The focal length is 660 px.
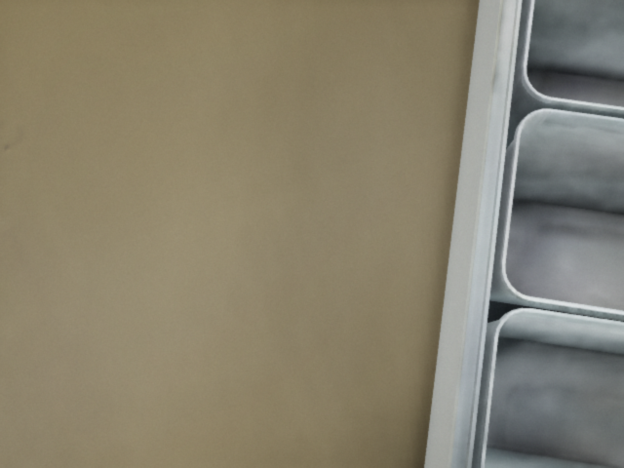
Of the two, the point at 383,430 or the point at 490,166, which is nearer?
the point at 490,166

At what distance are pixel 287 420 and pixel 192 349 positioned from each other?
5.0 cm

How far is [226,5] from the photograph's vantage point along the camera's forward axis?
0.307 m

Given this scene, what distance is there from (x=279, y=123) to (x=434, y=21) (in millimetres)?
84

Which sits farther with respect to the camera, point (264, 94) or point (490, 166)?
point (264, 94)

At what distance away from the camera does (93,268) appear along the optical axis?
0.952ft

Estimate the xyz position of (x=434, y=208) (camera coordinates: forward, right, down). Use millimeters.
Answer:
(288, 53, -11)

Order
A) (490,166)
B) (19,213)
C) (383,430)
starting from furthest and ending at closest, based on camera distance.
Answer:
(19,213), (383,430), (490,166)

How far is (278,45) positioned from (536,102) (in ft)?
0.456

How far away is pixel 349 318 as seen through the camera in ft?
0.926

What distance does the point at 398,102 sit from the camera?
0.296 meters

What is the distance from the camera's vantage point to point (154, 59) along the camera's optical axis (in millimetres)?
304

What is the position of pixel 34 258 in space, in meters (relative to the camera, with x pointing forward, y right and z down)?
(0.292, -0.122, 0.011)

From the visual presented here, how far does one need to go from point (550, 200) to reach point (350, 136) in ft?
0.291

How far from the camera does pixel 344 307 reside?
0.928 ft

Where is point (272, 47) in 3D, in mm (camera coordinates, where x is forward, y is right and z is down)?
(303, -18, -85)

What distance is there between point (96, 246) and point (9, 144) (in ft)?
0.206

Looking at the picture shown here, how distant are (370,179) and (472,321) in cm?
12.3

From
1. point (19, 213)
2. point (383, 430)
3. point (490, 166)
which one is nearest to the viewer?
point (490, 166)

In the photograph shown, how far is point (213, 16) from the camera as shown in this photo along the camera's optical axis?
30.6 cm

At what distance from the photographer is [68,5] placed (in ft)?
1.016

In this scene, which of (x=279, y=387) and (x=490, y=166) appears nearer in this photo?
(x=490, y=166)

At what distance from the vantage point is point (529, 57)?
0.916ft
